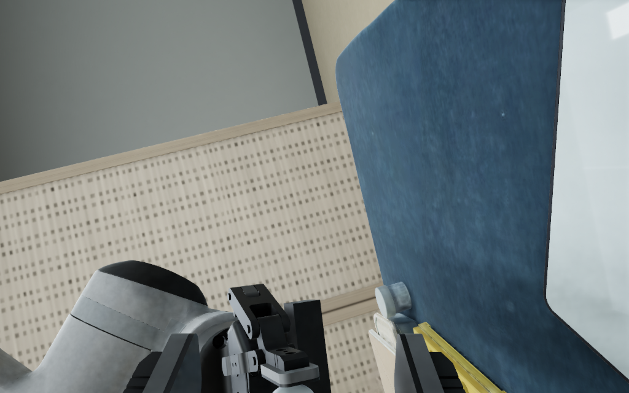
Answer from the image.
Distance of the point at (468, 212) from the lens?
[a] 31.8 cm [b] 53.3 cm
b
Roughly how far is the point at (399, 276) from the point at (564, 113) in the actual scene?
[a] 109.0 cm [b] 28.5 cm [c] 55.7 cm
c
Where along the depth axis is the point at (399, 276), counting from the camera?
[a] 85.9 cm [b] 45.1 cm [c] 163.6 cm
a
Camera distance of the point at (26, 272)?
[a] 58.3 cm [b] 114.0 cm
b
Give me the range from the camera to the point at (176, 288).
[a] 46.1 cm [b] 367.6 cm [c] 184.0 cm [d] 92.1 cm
a
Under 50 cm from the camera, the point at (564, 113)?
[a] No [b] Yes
b
